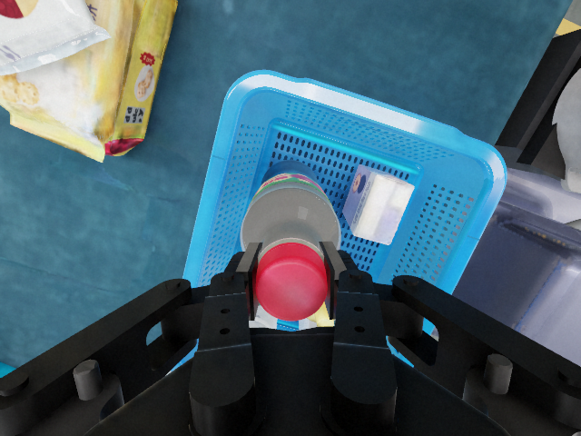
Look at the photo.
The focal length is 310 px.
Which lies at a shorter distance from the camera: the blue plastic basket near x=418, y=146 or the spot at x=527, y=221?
the blue plastic basket near x=418, y=146
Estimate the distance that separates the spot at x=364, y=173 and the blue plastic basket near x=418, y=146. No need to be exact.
2 inches
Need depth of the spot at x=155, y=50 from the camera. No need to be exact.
13 inches
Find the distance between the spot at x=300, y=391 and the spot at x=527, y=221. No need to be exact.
24 inches
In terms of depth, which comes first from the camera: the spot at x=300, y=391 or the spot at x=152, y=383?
the spot at x=300, y=391
